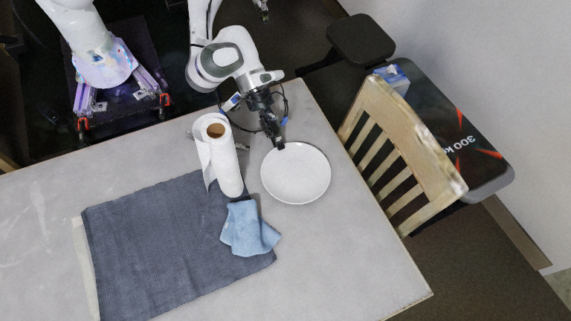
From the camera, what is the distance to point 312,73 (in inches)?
86.39

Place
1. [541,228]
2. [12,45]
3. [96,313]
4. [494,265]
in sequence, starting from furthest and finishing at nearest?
[494,265], [541,228], [12,45], [96,313]

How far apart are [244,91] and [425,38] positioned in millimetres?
1213

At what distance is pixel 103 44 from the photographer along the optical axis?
97.5 centimetres

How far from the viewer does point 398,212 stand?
174.7 centimetres

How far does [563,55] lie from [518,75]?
0.593 feet

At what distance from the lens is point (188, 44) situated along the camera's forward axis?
127.4 cm

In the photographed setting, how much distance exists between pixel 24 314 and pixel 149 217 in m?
0.341

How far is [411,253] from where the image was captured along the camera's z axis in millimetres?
1645

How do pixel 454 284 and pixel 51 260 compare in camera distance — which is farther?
pixel 454 284

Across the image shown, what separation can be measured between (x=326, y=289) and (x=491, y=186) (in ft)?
2.947

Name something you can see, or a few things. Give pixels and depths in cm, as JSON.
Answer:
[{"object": "chair", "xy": [392, 107], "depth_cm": 96.3}, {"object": "white paper towel roll", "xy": [218, 140], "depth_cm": 71.0}, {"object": "blue cloth", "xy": [249, 224], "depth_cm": 86.4}, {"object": "white plate", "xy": [285, 166], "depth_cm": 99.0}]

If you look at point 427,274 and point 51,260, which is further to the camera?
point 427,274

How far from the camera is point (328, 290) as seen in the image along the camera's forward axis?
839 mm

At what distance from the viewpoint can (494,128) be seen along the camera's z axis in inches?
60.93

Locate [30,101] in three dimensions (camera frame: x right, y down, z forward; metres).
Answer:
(-0.834, -0.194, 1.135)

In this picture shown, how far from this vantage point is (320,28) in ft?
7.864

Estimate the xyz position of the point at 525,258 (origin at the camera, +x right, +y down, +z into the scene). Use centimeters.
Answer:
(113.7, 46.7, 164.2)
